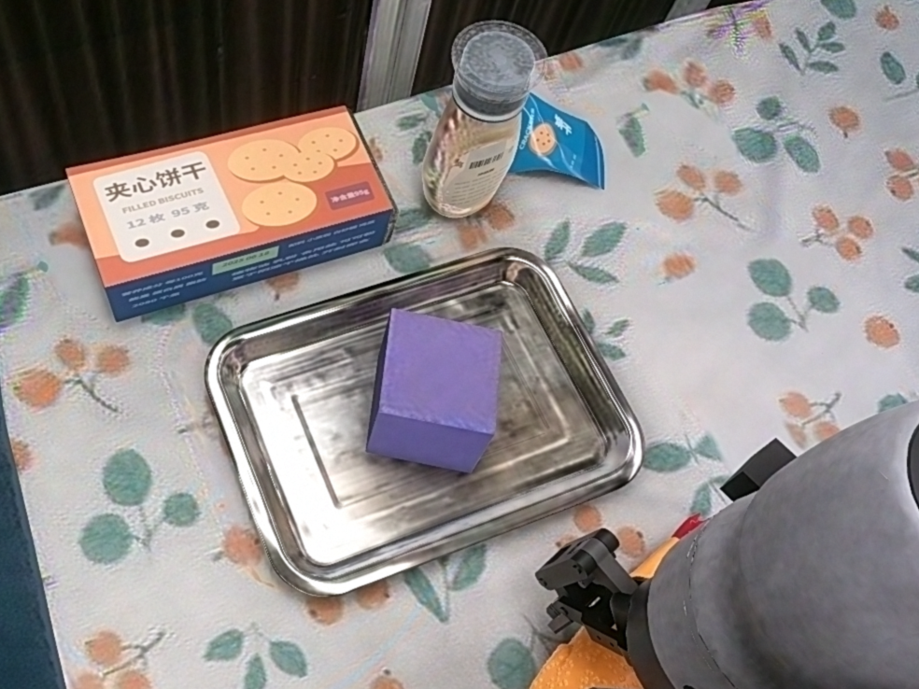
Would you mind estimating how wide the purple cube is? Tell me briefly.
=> Looks like 0.07m.
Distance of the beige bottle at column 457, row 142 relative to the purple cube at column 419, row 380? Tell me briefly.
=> Somewhere around 0.17m.
